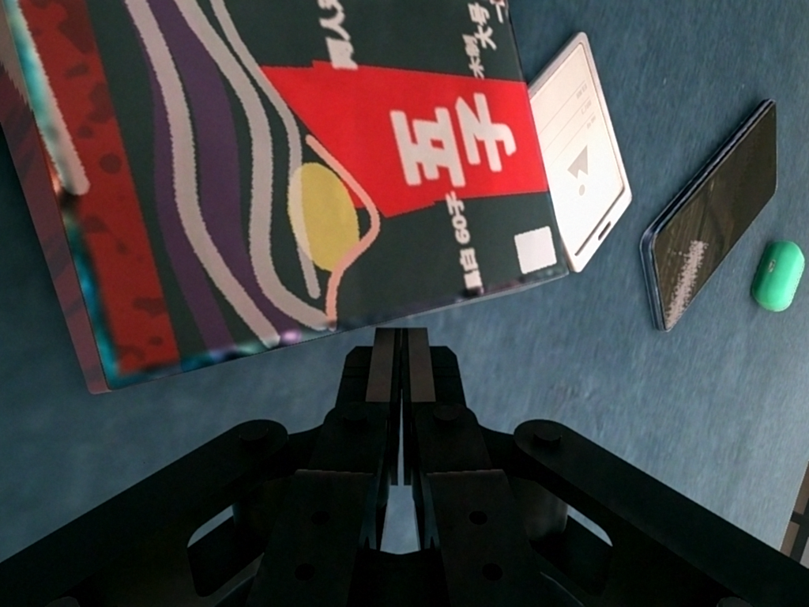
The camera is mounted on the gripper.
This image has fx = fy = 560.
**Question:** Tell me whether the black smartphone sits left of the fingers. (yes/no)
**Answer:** No.

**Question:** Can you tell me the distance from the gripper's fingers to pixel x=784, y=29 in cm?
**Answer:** About 40.2 centimetres.

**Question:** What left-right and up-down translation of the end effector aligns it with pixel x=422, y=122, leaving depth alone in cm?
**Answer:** Right by 0.6 centimetres; up by 5.8 centimetres.

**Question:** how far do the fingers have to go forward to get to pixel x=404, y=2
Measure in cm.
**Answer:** About 4.9 centimetres.

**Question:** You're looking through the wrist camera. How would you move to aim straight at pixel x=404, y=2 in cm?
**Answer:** Right by 0.1 centimetres; up by 8.8 centimetres.

